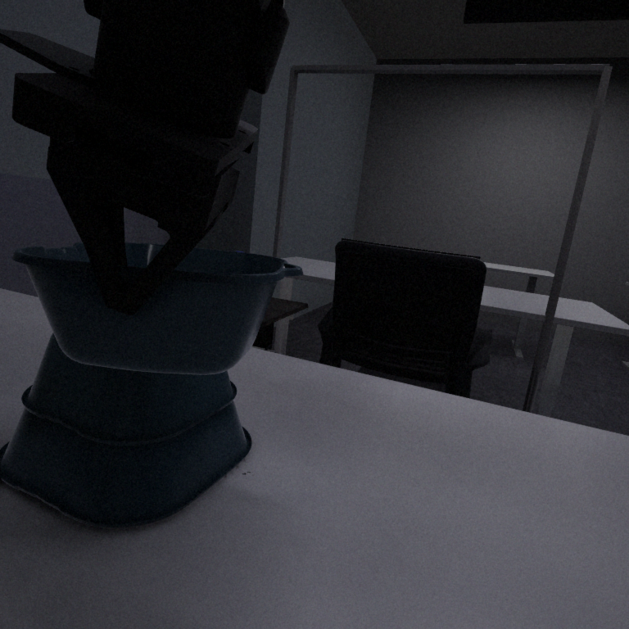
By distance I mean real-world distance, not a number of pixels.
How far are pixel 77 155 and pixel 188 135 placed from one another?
0.047 metres

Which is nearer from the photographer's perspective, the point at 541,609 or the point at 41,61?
the point at 41,61

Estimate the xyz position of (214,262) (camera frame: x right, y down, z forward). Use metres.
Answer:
(-0.082, -0.042, 0.355)

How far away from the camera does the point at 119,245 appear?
212 millimetres

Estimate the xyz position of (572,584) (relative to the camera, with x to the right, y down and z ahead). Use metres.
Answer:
(0.208, 0.217, 0.350)

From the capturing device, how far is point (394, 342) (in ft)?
4.565

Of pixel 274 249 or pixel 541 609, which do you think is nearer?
pixel 541 609

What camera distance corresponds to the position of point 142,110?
0.504 feet

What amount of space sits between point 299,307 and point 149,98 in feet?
5.570

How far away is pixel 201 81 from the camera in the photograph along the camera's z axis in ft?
0.501

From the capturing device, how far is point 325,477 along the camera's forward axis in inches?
17.83

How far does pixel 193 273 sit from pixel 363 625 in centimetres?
25.9

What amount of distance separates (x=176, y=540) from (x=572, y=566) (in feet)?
1.085

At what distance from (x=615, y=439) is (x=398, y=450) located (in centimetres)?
34.9

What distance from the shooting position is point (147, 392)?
1.203ft

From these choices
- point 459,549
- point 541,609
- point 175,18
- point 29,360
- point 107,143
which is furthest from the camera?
point 29,360

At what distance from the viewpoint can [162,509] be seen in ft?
1.209

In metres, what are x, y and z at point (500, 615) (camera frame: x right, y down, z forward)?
(0.133, 0.216, 0.313)

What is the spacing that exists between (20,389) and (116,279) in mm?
470

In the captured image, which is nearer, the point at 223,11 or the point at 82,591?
the point at 223,11

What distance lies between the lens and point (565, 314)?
5.579 feet

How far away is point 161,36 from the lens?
0.143 metres

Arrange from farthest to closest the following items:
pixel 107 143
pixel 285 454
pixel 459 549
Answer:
pixel 285 454 → pixel 459 549 → pixel 107 143
